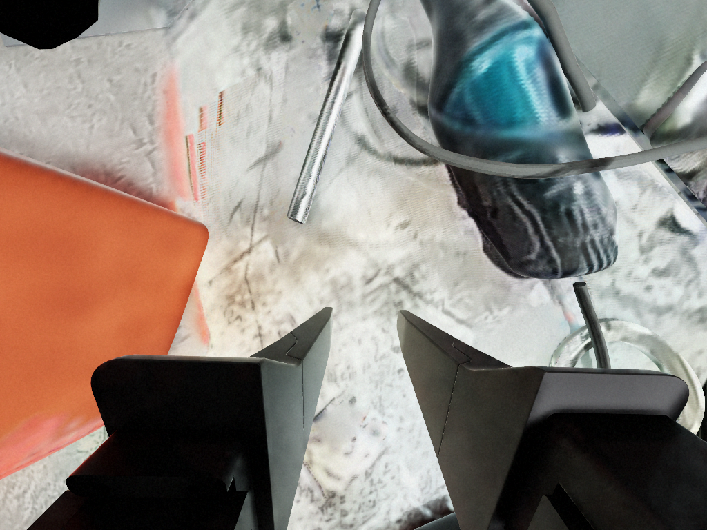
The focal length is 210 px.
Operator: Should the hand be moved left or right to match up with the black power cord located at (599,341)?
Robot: Right.
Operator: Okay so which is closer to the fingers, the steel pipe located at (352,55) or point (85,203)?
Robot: Point (85,203).
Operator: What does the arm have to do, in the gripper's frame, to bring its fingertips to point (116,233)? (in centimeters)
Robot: 19.3 centimeters to the left, 3.5 centimeters up, 7.2 centimeters forward.
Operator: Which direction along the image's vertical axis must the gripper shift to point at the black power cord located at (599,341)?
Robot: Down.
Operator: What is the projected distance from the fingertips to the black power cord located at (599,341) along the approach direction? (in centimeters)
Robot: 5.5 centimeters.
